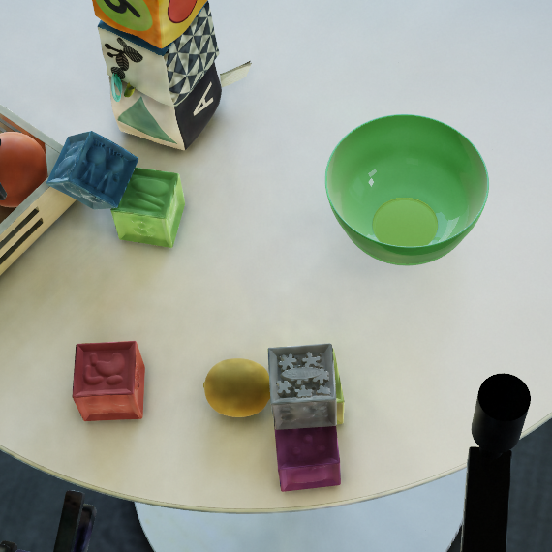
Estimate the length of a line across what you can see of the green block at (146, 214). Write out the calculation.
True size: about 7.5 cm
Edge pixels: (142, 242), (153, 169)
Apparent size = sqrt((153 - 142)^2 + (242 - 169)^2) = 74 px
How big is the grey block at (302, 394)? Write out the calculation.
True size: about 7.5 cm
Edge pixels: (299, 345), (305, 427)
Apparent size = sqrt((305 - 299)^2 + (427 - 345)^2) = 82 px
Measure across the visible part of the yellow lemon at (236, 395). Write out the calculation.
True size: about 5.3 cm
Edge pixels: (236, 358), (236, 417)
Apparent size = 417 - 358 = 59 px
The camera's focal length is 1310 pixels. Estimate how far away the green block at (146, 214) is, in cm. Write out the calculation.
Depth = focal length * true size / apparent size = 1310 * 7.5 / 74 = 132.8 cm
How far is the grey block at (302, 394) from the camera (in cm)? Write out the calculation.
Depth = focal length * true size / apparent size = 1310 * 7.5 / 82 = 119.8 cm
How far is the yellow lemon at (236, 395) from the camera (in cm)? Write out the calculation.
Depth = focal length * true size / apparent size = 1310 * 5.3 / 59 = 117.7 cm
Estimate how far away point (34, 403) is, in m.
1.21
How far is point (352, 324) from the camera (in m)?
1.25
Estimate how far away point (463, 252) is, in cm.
129.4
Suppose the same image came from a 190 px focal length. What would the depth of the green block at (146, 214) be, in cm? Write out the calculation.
Depth = focal length * true size / apparent size = 190 * 7.5 / 74 = 19.3 cm
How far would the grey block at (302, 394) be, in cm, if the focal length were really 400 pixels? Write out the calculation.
Depth = focal length * true size / apparent size = 400 * 7.5 / 82 = 36.6 cm
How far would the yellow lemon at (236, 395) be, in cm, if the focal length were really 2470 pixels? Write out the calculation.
Depth = focal length * true size / apparent size = 2470 * 5.3 / 59 = 221.9 cm
